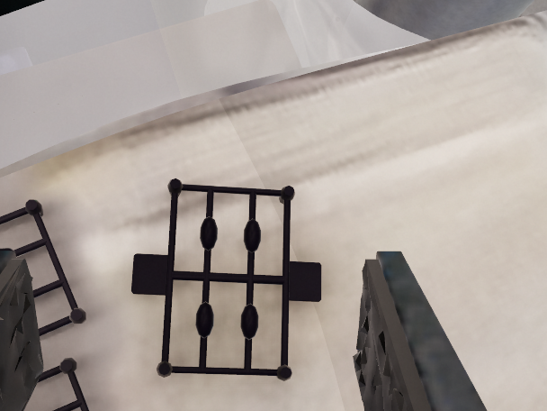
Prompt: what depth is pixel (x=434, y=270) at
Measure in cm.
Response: 23.5 cm

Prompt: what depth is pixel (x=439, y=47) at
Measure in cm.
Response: 25.8 cm

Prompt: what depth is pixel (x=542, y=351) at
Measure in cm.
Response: 23.2 cm

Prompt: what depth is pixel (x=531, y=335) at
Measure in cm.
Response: 23.3 cm

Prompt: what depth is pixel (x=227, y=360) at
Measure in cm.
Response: 21.6 cm

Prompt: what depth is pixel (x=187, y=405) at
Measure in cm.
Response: 21.1 cm

